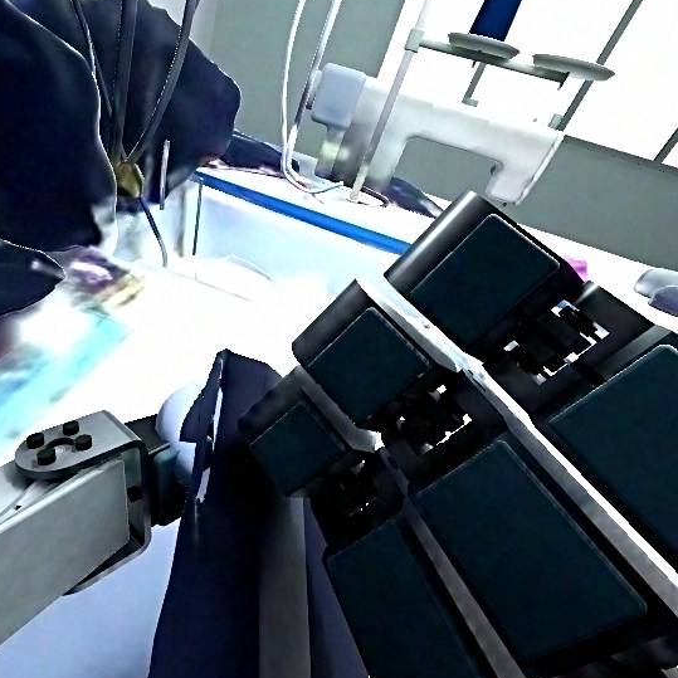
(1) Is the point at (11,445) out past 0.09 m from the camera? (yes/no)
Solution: yes
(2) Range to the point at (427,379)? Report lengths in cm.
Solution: 9.8 cm
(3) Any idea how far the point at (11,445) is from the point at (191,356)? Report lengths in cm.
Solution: 12.6 cm
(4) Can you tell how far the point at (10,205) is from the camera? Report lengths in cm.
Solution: 29.2 cm
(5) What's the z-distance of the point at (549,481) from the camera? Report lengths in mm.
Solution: 87 mm
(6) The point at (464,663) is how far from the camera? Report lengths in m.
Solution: 0.087 m
